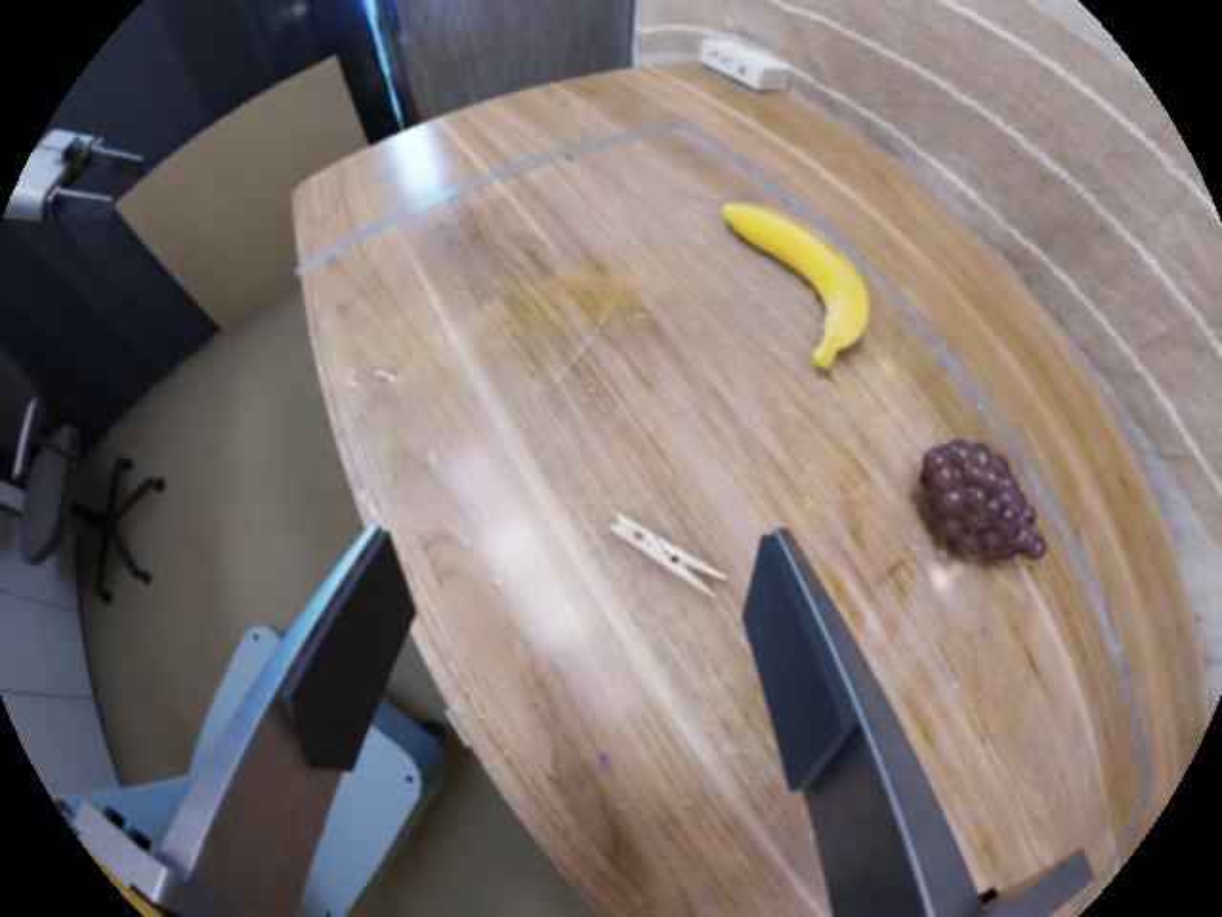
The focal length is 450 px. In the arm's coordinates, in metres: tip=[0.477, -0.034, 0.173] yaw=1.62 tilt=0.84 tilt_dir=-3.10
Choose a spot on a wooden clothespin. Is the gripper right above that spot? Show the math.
Wooden clothespin: at (652, 543)
Spot straight below the gripper: (592, 609)
Error right in the image: about 0.033 m
Error up in the image: about 0.036 m
Image right, in the arm's axes = (cos(yaw), sin(yaw)) = (cos(1.62), sin(1.62)) = (-0.049, 0.999)
Image up, in the arm's axes = (-sin(yaw), cos(yaw)) = (-0.999, -0.049)
Move = error right * image right + error up * image up = 0.033 * (-0.049, 0.999) + 0.036 * (-0.999, -0.049) = (-0.038, 0.031) m
Goal = tip + move = (0.477, -0.034) + (-0.038, 0.031) = (0.439, -0.003) m
Length of the move = sqrt((-0.038)^2 + 0.031^2) = 0.049 m
Lined up (within 0.02 m)? 0.049 >= 0.02, so no
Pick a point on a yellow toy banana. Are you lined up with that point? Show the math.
Yellow toy banana: at (841, 276)
Spot straight below the gripper: (592, 609)
Error right in the image: about 0.189 m
Error up in the image: about 0.231 m
Image right, in the arm's axes = (cos(yaw), sin(yaw)) = (cos(1.62), sin(1.62)) = (-0.049, 0.999)
Image up, in the arm's axes = (-sin(yaw), cos(yaw)) = (-0.999, -0.049)
Move = error right * image right + error up * image up = 0.189 * (-0.049, 0.999) + 0.231 * (-0.999, -0.049) = (-0.240, 0.177) m
Goal = tip + move = (0.477, -0.034) + (-0.240, 0.177) = (0.237, 0.143) m
Length of the move = sqrt((-0.240)^2 + 0.177^2) = 0.298 m
Lined up (within 0.02 m)? 0.298 >= 0.02, so no
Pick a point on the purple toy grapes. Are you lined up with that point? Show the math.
Purple toy grapes: at (972, 511)
Spot straight below the gripper: (592, 609)
Error right in the image: about 0.231 m
Error up in the image: about 0.038 m
Image right, in the arm's axes = (cos(yaw), sin(yaw)) = (cos(1.62), sin(1.62)) = (-0.049, 0.999)
Image up, in the arm's axes = (-sin(yaw), cos(yaw)) = (-0.999, -0.049)
Move = error right * image right + error up * image up = 0.231 * (-0.049, 0.999) + 0.038 * (-0.999, -0.049) = (-0.049, 0.229) m
Goal = tip + move = (0.477, -0.034) + (-0.049, 0.229) = (0.428, 0.195) m
Length of the move = sqrt((-0.049)^2 + 0.229^2) = 0.234 m
Lined up (within 0.02 m)? 0.234 >= 0.02, so no
